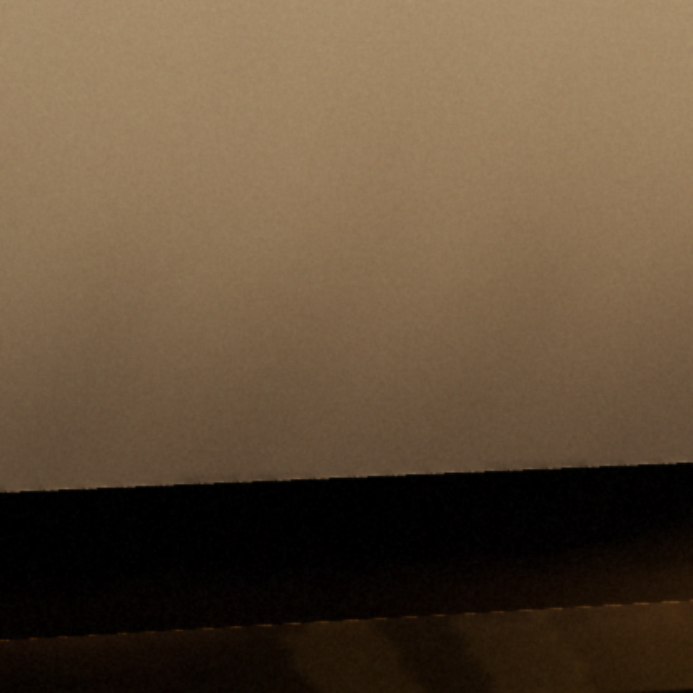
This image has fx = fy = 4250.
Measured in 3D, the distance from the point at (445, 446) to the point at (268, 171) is 0.7 ft.
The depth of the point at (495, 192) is 6.4 ft.
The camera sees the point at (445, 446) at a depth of 6.7 ft.
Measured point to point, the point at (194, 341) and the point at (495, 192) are 0.5 ft apart.
